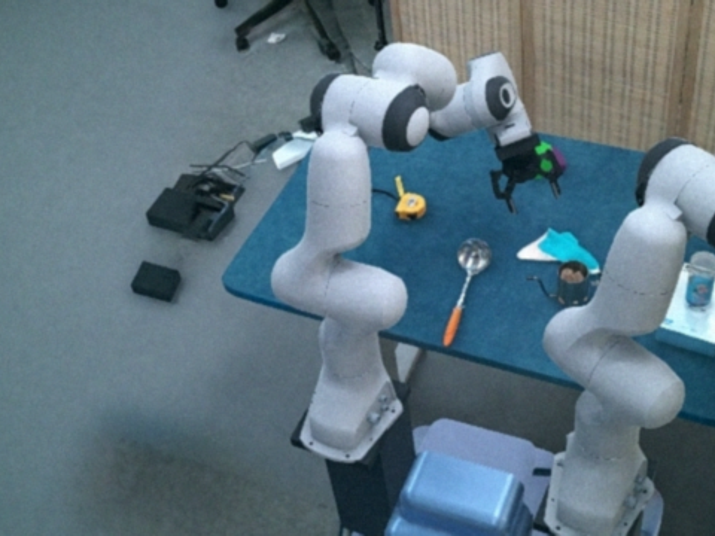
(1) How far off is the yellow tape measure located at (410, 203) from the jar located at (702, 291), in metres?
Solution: 0.70m
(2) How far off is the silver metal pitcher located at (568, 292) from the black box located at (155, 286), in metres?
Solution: 1.65m
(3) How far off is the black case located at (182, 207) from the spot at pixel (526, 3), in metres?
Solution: 1.35m
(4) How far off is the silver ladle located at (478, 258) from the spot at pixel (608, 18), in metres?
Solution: 0.97m
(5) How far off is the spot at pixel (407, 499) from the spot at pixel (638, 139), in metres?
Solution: 1.62m
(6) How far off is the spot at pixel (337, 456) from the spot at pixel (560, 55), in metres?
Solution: 1.59m
